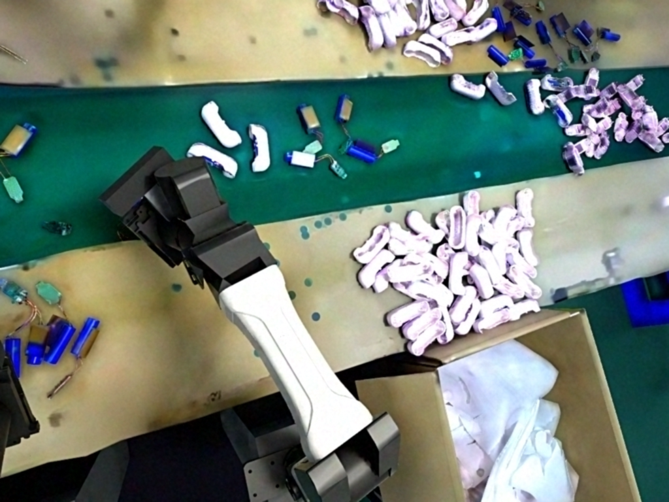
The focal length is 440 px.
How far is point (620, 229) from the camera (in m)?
1.179
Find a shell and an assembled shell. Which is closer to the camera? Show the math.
Shell: pixel (411, 329), depth ≈ 91.1 cm
Assembled shell: pixel (200, 149), depth ≈ 80.0 cm
Depths: 80.0 < 91.1
Closer: assembled shell
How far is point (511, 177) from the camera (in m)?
1.088
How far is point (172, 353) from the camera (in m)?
0.747
